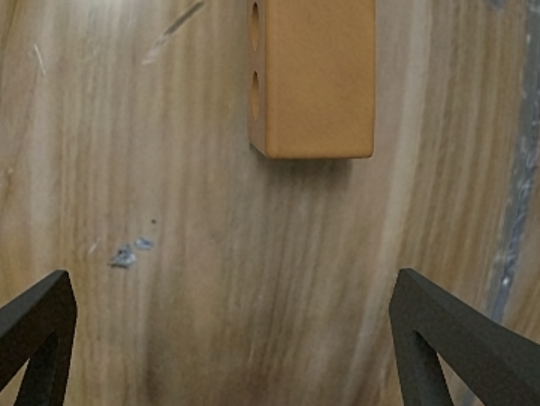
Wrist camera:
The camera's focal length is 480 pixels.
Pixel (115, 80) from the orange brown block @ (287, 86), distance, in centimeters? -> 8.7
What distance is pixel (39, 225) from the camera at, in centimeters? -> 21.4
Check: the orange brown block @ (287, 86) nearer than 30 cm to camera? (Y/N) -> Y.
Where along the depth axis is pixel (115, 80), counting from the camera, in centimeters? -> 20.4
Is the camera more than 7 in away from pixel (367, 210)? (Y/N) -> Y.
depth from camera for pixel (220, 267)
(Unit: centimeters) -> 23.5
